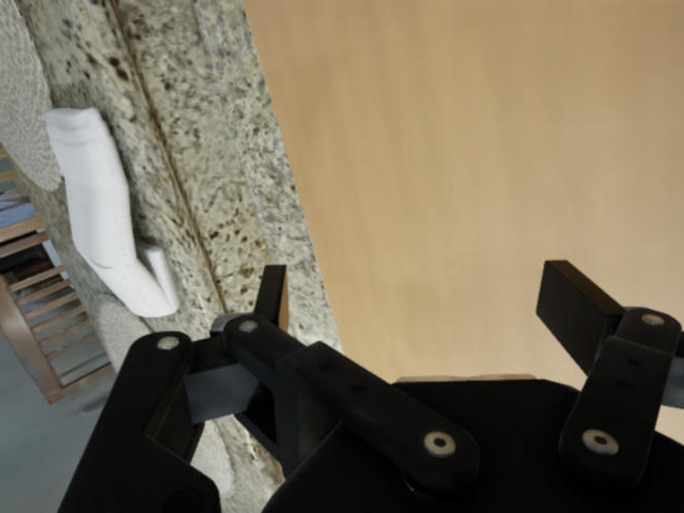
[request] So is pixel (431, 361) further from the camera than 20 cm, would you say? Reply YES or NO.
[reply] YES
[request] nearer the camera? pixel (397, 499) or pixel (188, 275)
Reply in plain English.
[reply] That would be pixel (397, 499).
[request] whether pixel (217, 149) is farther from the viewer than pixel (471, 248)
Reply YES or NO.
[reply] YES
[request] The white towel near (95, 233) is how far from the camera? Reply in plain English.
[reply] 45.0 cm from the camera.
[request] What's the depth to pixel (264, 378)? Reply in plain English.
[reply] I'd estimate 10.2 cm.
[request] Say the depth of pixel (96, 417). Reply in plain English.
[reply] That's 129.2 cm.
